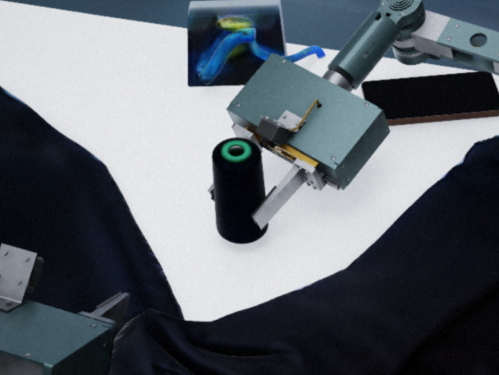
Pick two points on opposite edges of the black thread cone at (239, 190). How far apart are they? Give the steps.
True size ≈ 5.1 cm
Opposite edges: (214, 192), (265, 188)
Size in pixels = √((265 - 214)² + (192 - 188)²) = 51 px
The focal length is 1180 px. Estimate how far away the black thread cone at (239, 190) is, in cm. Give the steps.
Depth = focal length × true size / size in pixels = 1180 × 5.1 / 51 = 118.0 cm
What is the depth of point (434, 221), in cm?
123.3
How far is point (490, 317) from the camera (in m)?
1.112
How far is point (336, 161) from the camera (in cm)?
118.7
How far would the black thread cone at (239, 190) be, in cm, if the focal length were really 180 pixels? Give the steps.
Depth = focal length × true size / size in pixels = 180 × 5.1 / 51 = 18.0 cm
